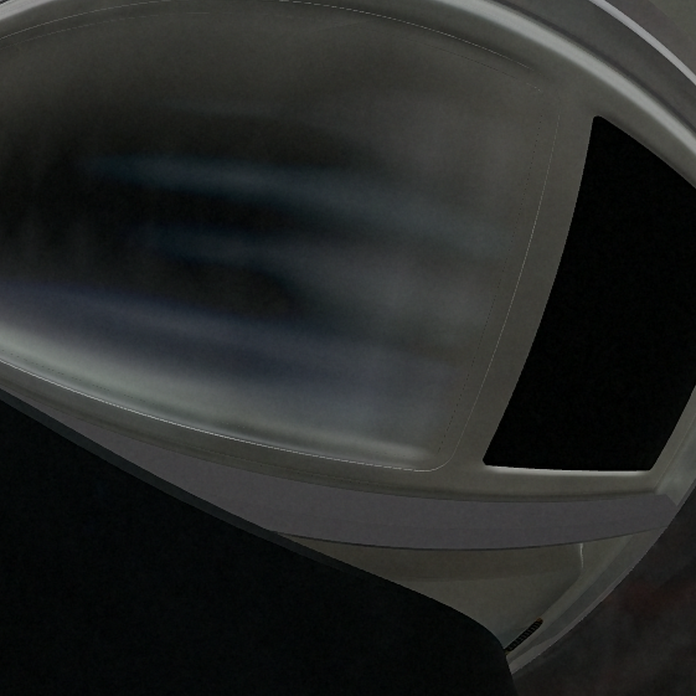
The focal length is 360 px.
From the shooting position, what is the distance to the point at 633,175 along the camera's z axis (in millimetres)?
88

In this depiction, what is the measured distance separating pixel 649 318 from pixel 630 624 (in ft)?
0.628

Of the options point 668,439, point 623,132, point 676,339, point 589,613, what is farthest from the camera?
point 589,613

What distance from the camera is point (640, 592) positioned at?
0.415 ft

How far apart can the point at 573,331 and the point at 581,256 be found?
0.027m

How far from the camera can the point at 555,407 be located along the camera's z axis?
0.120 meters

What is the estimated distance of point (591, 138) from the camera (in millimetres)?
85

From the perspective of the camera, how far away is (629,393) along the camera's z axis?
120mm

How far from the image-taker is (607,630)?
0.444 ft

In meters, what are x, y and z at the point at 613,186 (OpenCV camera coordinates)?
(0.092, -0.056, 0.091)

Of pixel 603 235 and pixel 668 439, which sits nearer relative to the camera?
pixel 603 235

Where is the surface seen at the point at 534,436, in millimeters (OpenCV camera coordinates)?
(73, 35, 125)

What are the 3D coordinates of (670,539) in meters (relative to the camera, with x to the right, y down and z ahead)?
(0.182, 0.113, 0.123)

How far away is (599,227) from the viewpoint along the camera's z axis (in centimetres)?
9.6

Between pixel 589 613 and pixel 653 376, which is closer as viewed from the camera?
pixel 653 376

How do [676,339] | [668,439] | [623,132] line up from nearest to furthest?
1. [623,132]
2. [676,339]
3. [668,439]

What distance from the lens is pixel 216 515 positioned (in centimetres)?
10.3

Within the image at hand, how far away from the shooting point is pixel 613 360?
0.374 feet

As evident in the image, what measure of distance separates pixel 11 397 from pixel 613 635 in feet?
1.106

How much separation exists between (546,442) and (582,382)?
0.094 feet

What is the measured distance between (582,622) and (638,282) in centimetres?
23.4

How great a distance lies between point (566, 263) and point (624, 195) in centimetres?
3.8

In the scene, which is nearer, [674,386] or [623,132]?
[623,132]
